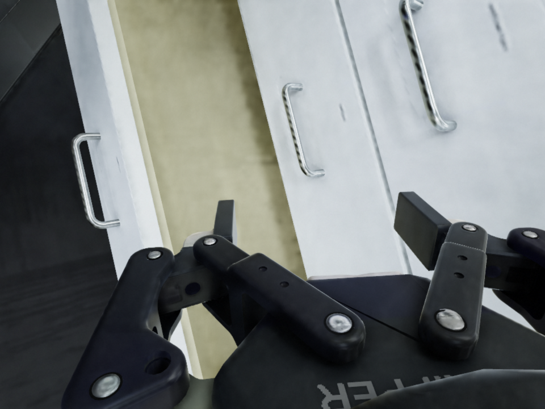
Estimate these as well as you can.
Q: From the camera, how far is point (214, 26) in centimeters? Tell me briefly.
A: 55.3 cm.
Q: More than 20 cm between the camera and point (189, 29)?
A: Yep
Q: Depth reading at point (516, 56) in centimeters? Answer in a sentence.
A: It's roughly 22.0 cm from the lens.
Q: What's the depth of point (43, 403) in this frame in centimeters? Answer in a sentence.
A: It's about 65.1 cm away.
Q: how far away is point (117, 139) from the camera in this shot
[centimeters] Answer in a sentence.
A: It's about 31.7 cm away.
